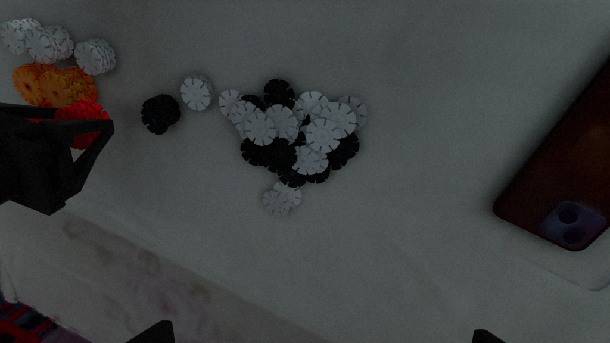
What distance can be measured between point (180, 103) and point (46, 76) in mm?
146

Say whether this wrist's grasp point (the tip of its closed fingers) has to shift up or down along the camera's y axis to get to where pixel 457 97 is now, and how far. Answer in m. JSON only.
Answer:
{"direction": "up", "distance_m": 0.104}

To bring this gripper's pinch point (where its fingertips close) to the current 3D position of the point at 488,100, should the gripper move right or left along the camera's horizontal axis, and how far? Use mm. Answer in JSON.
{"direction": "right", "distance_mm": 133}

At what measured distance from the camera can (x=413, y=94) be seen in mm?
302

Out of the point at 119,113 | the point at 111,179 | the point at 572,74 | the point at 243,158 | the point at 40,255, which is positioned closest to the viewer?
the point at 572,74

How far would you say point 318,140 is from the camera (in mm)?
336

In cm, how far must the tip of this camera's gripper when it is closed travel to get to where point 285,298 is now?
38.4

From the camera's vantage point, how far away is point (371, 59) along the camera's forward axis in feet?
0.99

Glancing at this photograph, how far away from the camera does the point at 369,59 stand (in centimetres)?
30.2

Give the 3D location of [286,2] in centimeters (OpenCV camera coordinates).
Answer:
(-1.5, -13.5, 30.4)

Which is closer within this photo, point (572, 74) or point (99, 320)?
point (572, 74)

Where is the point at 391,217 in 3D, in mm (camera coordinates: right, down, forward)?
(82, 44, 363)

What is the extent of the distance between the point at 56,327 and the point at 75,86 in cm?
60.8

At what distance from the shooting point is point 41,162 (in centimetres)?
28.4

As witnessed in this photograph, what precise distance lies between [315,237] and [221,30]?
0.744ft

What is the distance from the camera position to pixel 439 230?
0.35 m

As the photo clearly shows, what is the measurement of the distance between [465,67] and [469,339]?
0.28 m

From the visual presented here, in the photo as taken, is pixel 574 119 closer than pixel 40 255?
Yes

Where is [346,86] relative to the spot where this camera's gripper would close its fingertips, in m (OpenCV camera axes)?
(0.030, -0.120, 0.212)

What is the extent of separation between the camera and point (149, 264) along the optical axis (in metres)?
0.55

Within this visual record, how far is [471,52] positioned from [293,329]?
0.39m

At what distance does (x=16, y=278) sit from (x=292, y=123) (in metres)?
0.73

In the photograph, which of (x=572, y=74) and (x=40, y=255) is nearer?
(x=572, y=74)

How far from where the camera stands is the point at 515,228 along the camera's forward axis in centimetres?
32.4

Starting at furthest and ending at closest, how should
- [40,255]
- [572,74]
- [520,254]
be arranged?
[40,255]
[520,254]
[572,74]

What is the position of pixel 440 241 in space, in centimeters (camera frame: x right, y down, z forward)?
(12.7, 6.6, 35.6)

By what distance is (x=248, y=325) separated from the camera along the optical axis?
1.740ft
